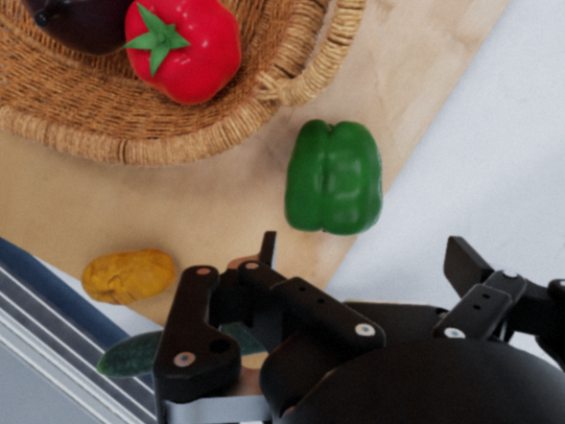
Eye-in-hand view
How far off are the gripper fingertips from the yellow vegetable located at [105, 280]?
25.0 centimeters
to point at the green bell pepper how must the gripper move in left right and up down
left 1.3 centimeters, then up 3.0 centimeters
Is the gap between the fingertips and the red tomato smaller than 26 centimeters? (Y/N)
Y
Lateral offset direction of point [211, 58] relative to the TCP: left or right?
left
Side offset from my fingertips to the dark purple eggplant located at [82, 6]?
left 17.8 centimeters
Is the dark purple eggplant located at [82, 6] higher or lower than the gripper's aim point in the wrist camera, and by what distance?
up 13.0 centimeters
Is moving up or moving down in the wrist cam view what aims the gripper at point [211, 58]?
up
